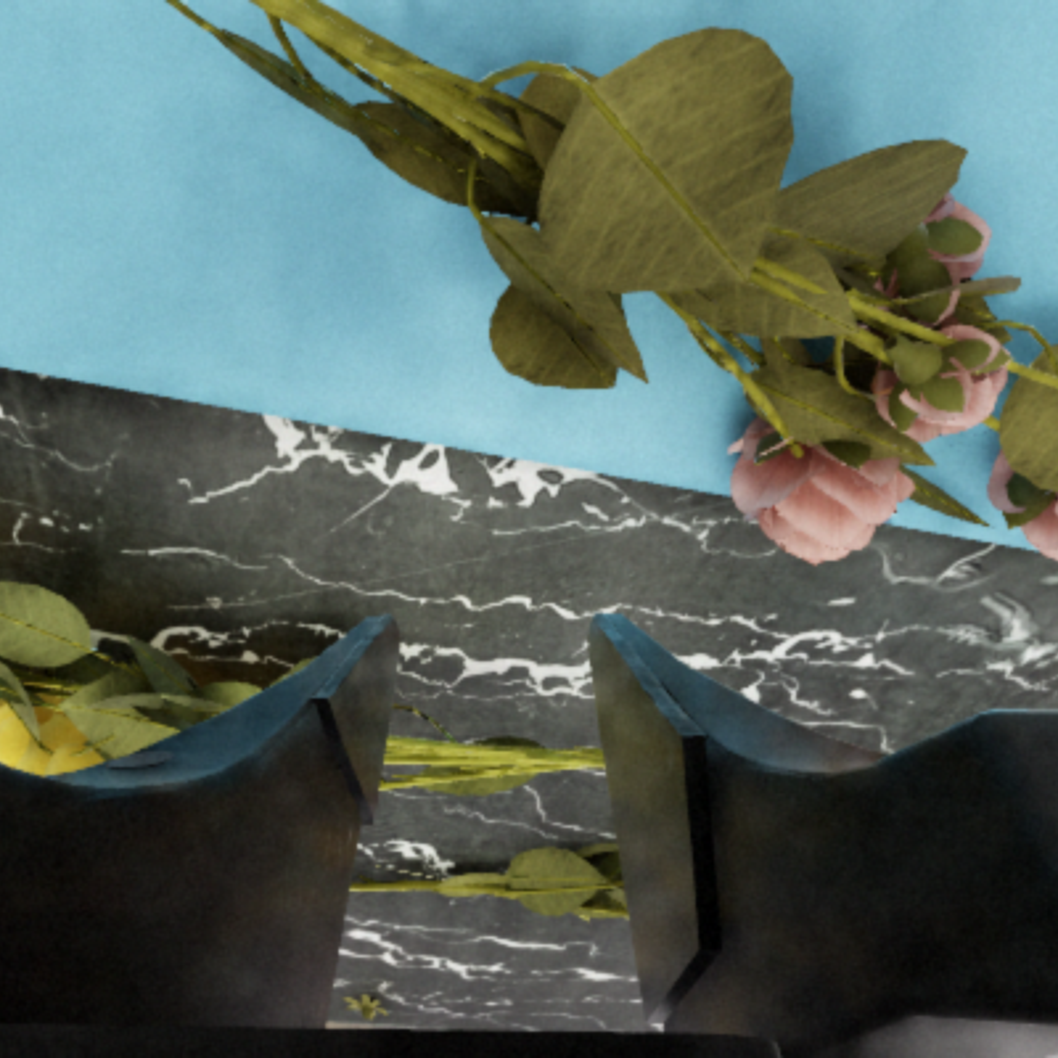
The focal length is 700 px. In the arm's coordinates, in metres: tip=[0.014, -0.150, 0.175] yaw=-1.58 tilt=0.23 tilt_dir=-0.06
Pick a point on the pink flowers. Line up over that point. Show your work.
Pink flowers: pixel (892, 231)
Going straight down, the gripper lands at: (493, 398)
Error right in the picture: about 0.090 m
Error up in the picture: about 0.057 m
Picture right, in the arm's axes = (cos(yaw), sin(yaw)) = (cos(-1.58), sin(-1.58)) = (-0.009, -1.000)
Picture up, in the arm's axes = (-sin(yaw), cos(yaw)) = (1.000, -0.009)
Move = error right * picture right + error up * picture up = 0.090 * (-0.009, -1.000) + 0.057 * (1.000, -0.009) = (0.056, -0.091) m
New position = tip + move = (0.014, -0.150) + (0.056, -0.091) = (0.070, -0.241) m
Distance to move = sqrt(0.056^2 + (-0.091)^2) = 0.107 m
Lined up already (within 0.02 m)? 0.107 >= 0.02, so no
